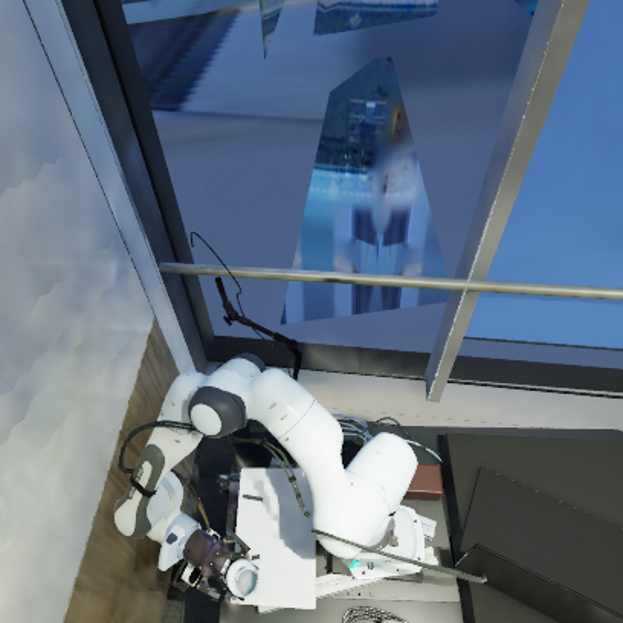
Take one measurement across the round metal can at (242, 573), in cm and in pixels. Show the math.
Physical size ~ 8.9 cm
Endpoints: (242, 558), (242, 597)
Size in pixels = 597 - 558 = 39 px
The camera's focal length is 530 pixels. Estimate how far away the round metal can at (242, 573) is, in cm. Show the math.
Depth = focal length * physical size / size in pixels = 530 * 8.9 / 39 = 120.9 cm
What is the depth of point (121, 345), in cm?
146.4
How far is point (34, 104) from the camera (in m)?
1.009
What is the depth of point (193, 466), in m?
2.278
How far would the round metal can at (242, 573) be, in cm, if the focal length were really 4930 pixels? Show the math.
Depth = focal length * physical size / size in pixels = 4930 * 8.9 / 39 = 1125.1 cm
